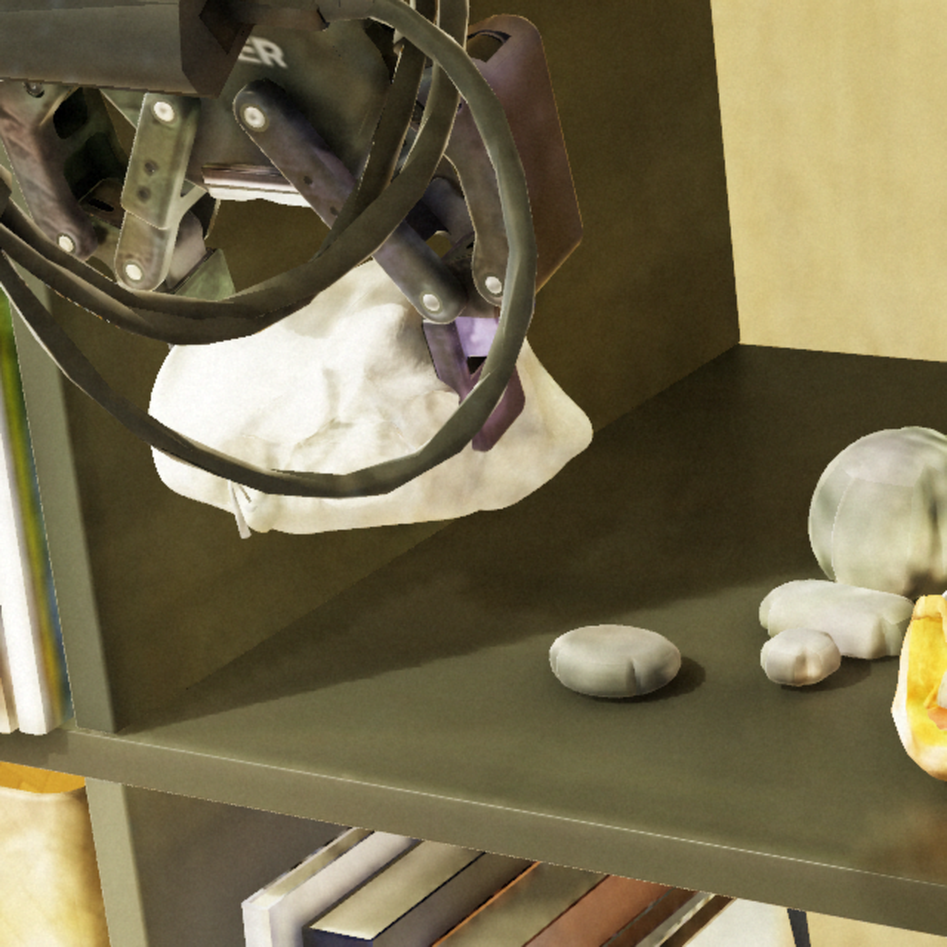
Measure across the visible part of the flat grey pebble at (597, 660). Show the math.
Real size ≈ 3.9 cm
Endpoints: (550, 660), (680, 660)
Apparent size = 680 - 550 = 130 px
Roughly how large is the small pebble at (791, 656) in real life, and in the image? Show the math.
Real size ≈ 2.4 cm
Endpoints: (760, 656), (840, 656)
Apparent size = 840 - 760 = 80 px
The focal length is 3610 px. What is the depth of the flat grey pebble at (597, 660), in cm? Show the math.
Distance from the camera = focal length × real size / apparent size = 3610 × 3.9 / 130 = 108.3 cm
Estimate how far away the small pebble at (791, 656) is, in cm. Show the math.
Distance from the camera = focal length × real size / apparent size = 3610 × 2.4 / 80 = 108.3 cm
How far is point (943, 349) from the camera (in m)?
1.359
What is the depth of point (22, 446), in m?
1.076
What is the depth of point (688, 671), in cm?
109.1
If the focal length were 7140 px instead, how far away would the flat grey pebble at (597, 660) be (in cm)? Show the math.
Distance from the camera = focal length × real size / apparent size = 7140 × 3.9 / 130 = 214.2 cm
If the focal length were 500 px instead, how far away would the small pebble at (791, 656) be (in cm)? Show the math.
Distance from the camera = focal length × real size / apparent size = 500 × 2.4 / 80 = 15.0 cm
